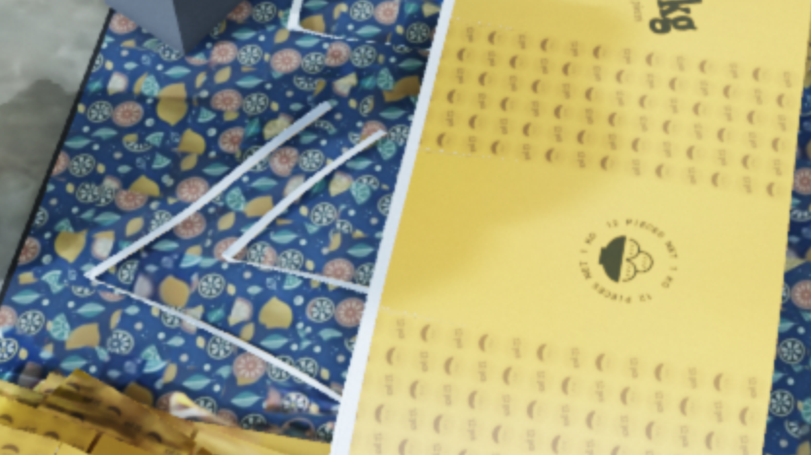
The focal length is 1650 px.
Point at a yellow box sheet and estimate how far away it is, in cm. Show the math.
Pixel: (586, 290)
Endpoints: (410, 178), (787, 241)
Apparent span = sqrt((787 - 410)^2 + (241 - 178)^2) = 382 px
Actual span ≈ 39.8 cm
Depth = focal length * actual span / apparent span = 1650 * 39.8 / 382 = 171.9 cm
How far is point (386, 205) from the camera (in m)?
2.026
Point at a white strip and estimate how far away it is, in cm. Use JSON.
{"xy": [226, 181], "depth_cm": 199.9}
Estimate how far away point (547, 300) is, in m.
1.663
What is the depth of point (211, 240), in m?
1.990
